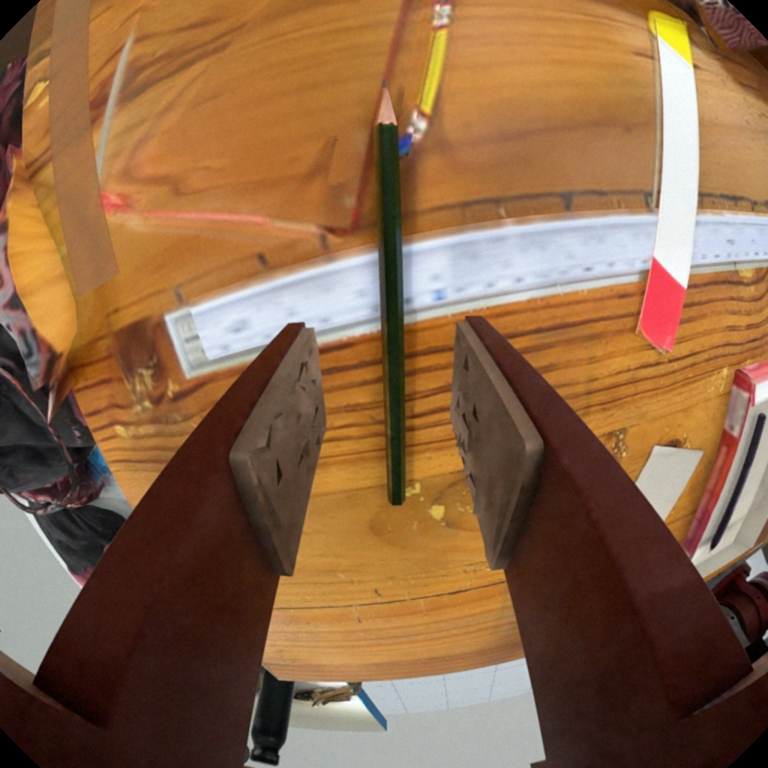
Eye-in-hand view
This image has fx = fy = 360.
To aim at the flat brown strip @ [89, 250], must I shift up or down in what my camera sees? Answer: up
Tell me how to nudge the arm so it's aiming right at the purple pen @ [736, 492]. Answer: right 24.8 cm, down 10.8 cm
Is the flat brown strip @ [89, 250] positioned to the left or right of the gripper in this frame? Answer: left
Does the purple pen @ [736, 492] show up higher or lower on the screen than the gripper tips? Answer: lower
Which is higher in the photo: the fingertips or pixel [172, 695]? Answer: the fingertips
